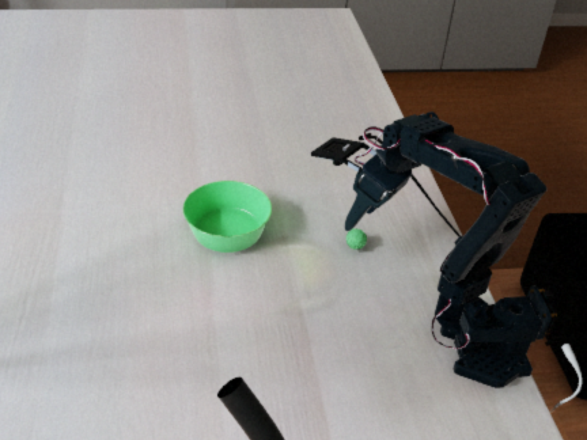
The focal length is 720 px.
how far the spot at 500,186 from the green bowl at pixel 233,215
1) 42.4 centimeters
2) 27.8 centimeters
1
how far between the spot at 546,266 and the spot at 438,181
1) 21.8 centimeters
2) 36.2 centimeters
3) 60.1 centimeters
3
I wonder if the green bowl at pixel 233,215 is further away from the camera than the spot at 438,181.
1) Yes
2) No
2
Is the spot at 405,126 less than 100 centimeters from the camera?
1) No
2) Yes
2
